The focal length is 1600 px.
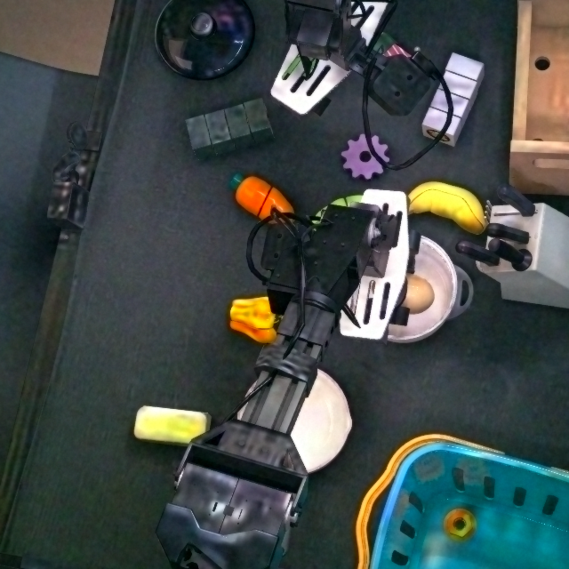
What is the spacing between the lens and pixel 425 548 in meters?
1.675

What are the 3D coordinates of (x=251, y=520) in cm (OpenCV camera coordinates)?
(-2.6, 18.4, 125.4)

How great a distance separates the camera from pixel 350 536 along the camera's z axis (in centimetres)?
169.1

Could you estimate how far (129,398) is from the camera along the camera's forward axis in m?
1.759

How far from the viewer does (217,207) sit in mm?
1802

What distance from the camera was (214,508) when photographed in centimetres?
126.0

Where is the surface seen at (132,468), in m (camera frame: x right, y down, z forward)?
(-0.164, 0.200, 1.739)

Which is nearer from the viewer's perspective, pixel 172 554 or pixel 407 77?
pixel 172 554

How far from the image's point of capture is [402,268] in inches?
61.08

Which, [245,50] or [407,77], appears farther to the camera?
[245,50]

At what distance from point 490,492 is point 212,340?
1.129 ft

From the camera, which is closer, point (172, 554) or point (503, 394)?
point (172, 554)

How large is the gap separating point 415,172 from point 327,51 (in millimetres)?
311

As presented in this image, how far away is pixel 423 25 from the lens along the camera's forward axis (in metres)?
1.824

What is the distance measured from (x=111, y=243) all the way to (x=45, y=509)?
30.6cm

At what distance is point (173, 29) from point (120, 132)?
0.436 ft

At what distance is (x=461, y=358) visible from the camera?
5.652 feet

